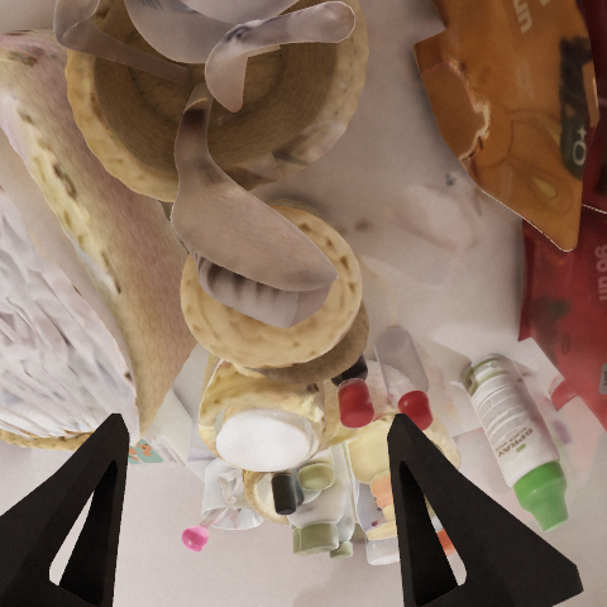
Euclidean distance, fingertips → the translucent plastic utensil near x=235, y=47?
Answer:
10.8 centimetres.
The gripper needs to line up with the orange snack bag near x=511, y=110; what side-to-side move does that take?
Answer:
11.9 centimetres right.
For pixel x=500, y=133, what's the left/right correction for the gripper?
Answer:
12.0 centimetres right.
